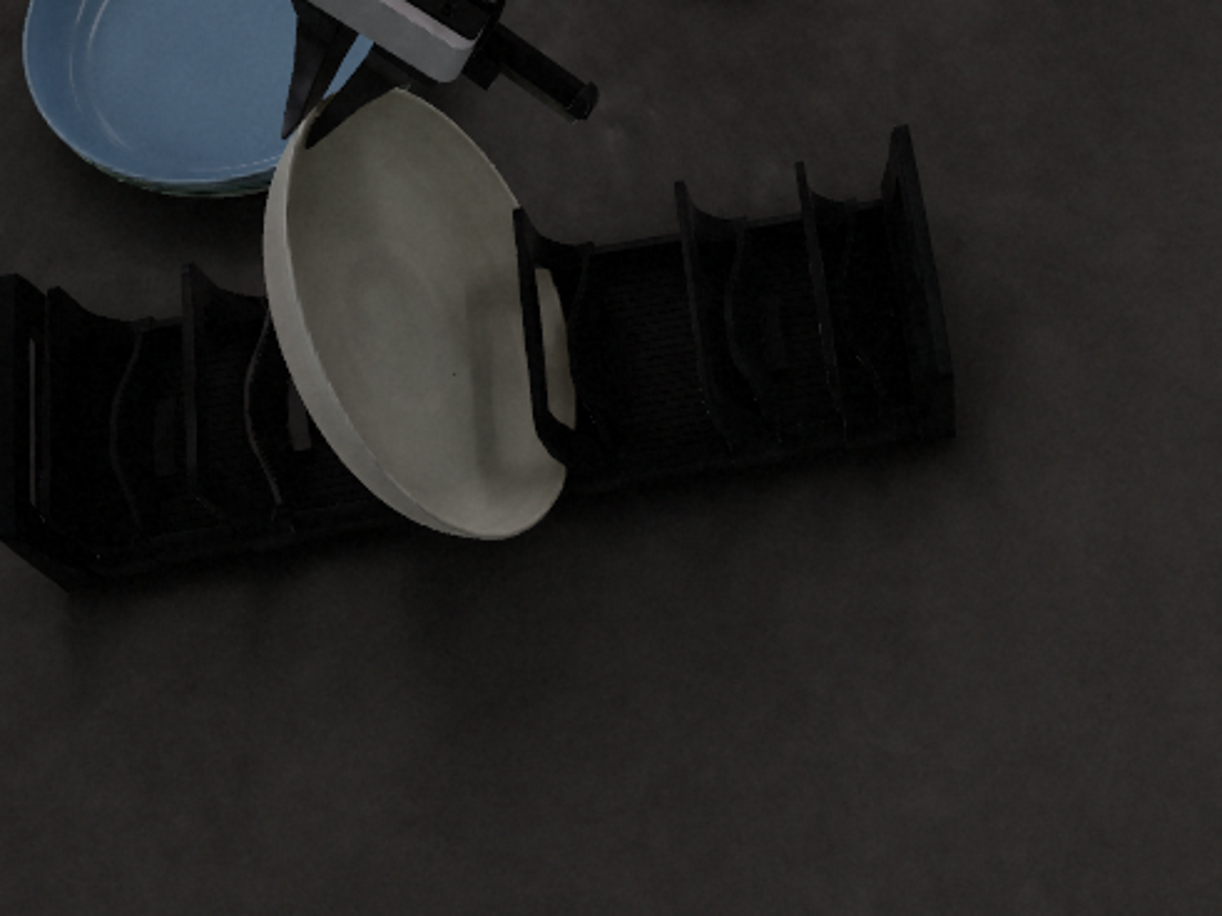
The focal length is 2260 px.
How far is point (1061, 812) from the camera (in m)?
0.936
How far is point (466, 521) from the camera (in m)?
0.928
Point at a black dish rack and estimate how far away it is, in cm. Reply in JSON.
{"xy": [849, 280], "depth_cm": 101.8}
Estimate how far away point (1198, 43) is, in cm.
109.3
